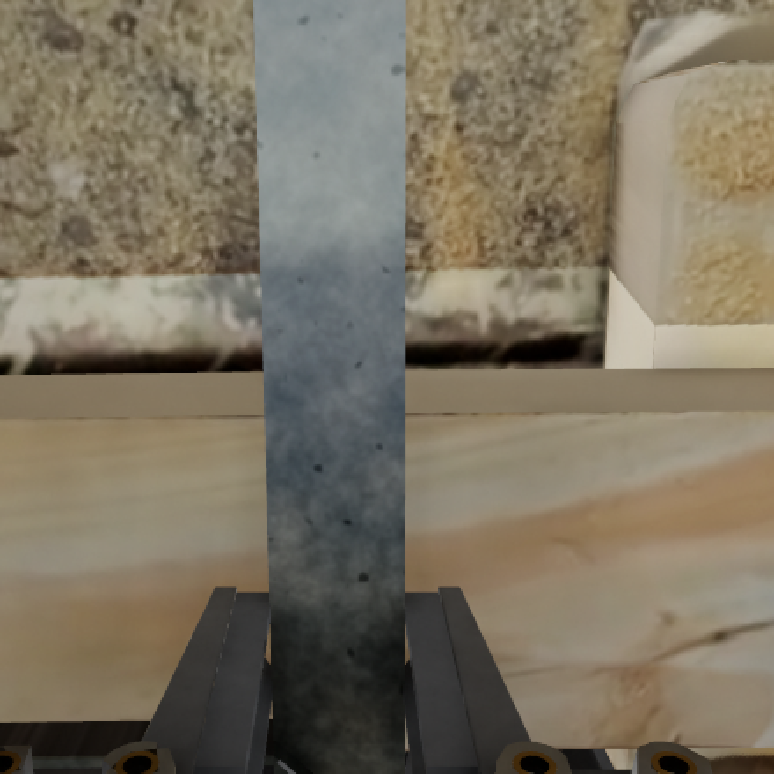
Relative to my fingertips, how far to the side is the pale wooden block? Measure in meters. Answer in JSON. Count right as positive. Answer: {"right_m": 0.124}
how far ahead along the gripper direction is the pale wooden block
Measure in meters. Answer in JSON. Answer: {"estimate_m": 0.097}
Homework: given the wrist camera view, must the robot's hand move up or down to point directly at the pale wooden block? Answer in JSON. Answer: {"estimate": "up"}
